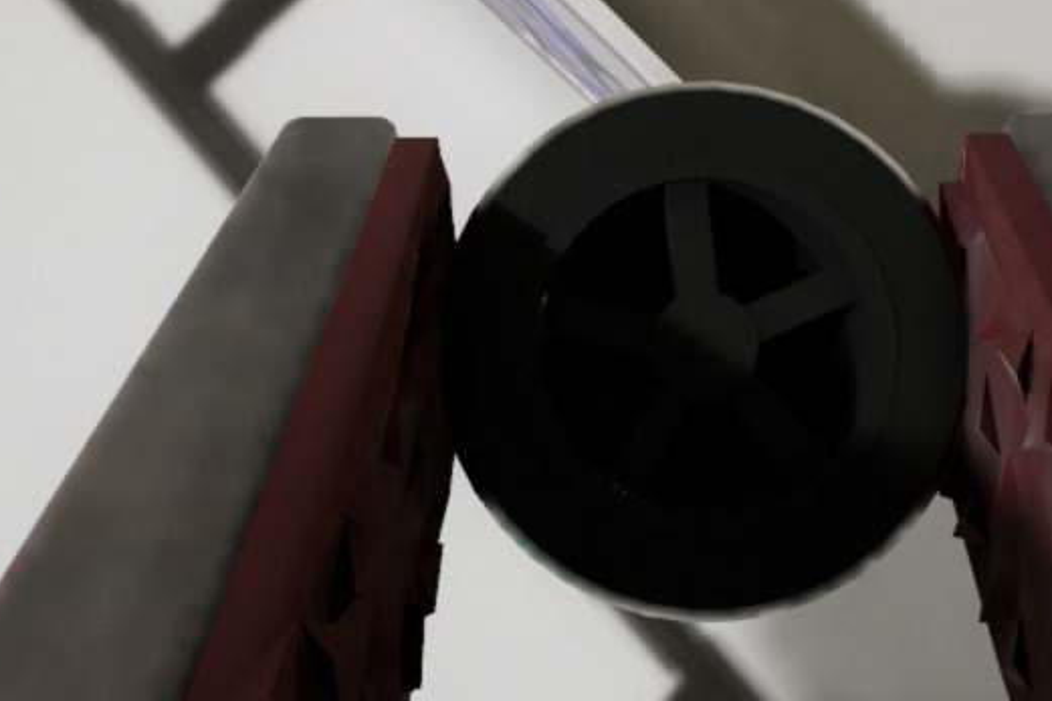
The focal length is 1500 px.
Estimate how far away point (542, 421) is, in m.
0.066
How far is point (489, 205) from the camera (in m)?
0.068
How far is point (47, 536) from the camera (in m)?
0.043
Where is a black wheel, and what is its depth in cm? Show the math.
Pixel: (750, 374)
Edge pixels: (703, 81), (703, 622)
Size in pixels = 622 - 81 = 541 px
Real size ≈ 2.4 cm
Distance from the camera = focal length * real size / size in pixels = 1500 * 2.4 / 541 = 6.7 cm
